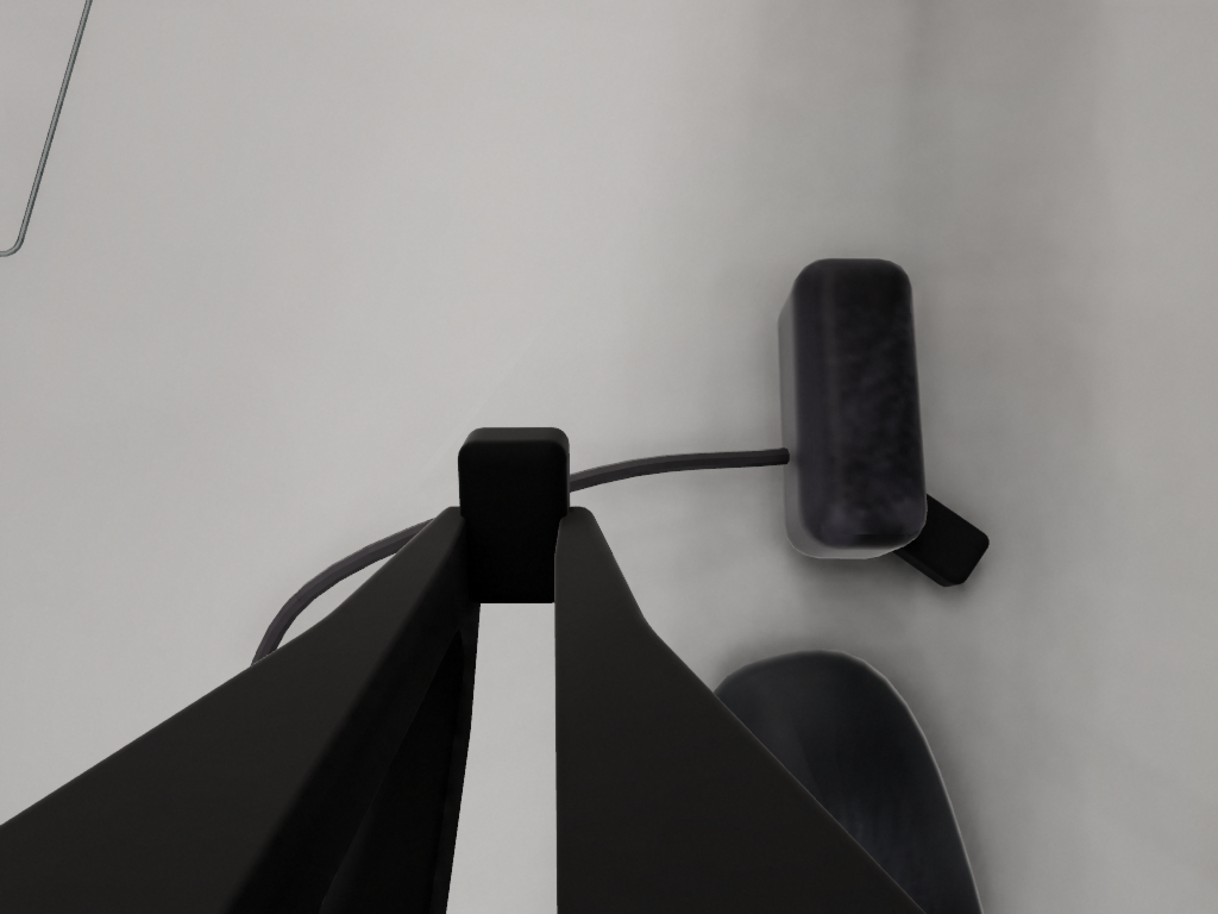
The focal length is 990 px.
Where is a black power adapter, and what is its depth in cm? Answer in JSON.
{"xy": [871, 494], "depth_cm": 22.5}
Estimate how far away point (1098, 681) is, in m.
0.26
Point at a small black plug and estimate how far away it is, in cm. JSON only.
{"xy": [495, 490], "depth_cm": 10.7}
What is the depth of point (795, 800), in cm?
5.7
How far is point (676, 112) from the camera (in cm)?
28.9
